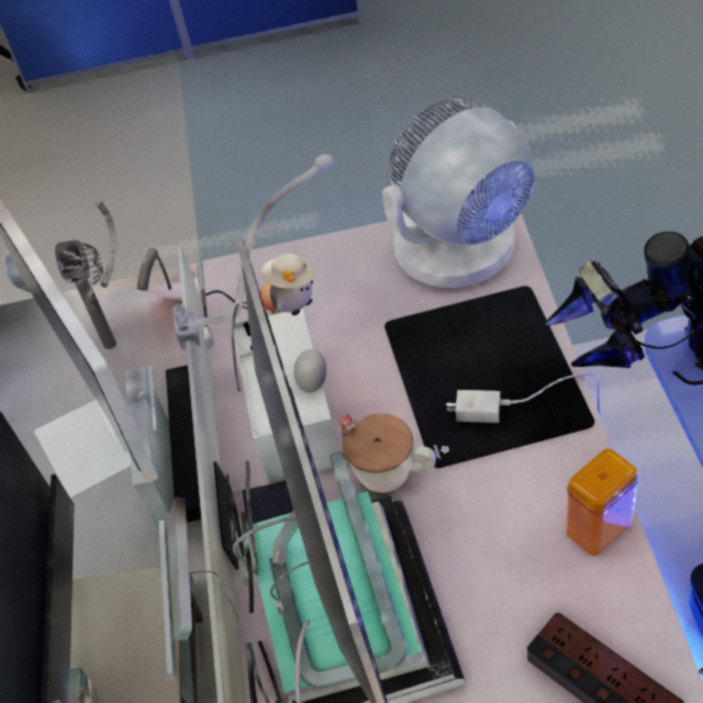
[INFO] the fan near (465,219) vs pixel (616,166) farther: Pixel (616,166)
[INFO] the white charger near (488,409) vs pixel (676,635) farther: The white charger near (488,409)
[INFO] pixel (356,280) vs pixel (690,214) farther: Pixel (690,214)
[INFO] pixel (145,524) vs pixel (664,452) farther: Pixel (664,452)
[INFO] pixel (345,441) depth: 1.57 m
